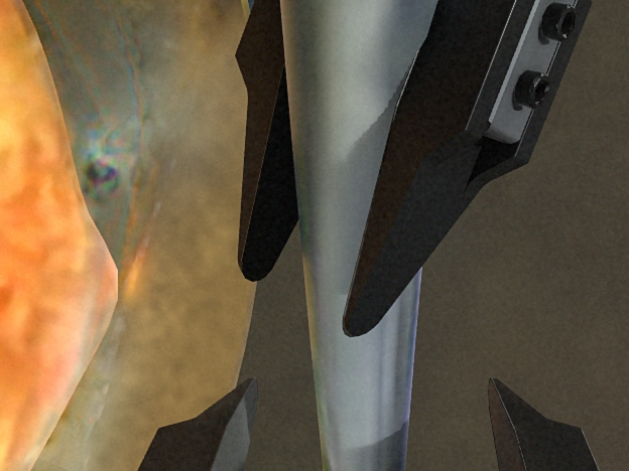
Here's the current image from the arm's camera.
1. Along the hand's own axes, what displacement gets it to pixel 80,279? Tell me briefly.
Go 16.9cm to the left, 7.8cm down and 27.8cm forward.
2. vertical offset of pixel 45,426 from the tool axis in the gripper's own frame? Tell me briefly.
Looks like 14.8cm down.
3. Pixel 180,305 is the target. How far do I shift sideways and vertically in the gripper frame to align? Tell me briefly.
The gripper should go 11.7cm to the left and 9.9cm down.
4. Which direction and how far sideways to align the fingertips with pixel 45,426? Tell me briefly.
Something like 18.2cm to the left.
